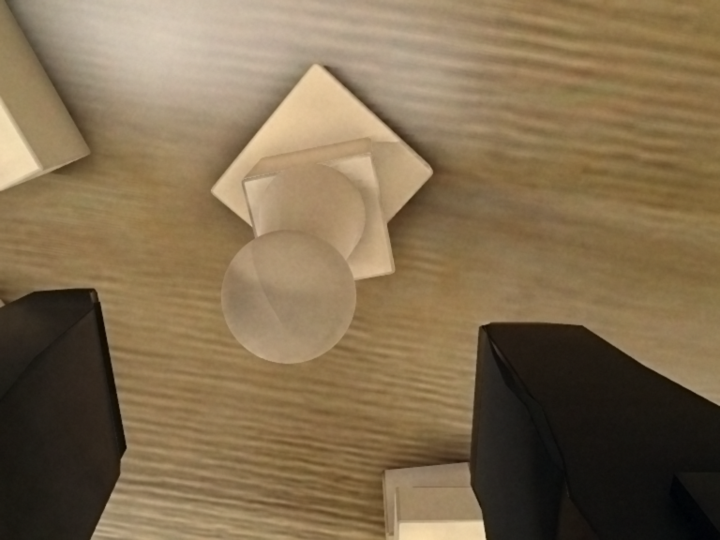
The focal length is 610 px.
<question>Guess how far the surface at [573, 221] is from the lens. I need it in cm. A rough figure will do.</question>
<answer>18 cm</answer>
<question>depth from camera for the surface at [501, 67]
I need it in cm. A rough figure will do.</question>
<answer>17 cm</answer>
<question>Depth to the surface at [487, 157], please. I need it in cm. A rough figure will do.</question>
<answer>18 cm</answer>
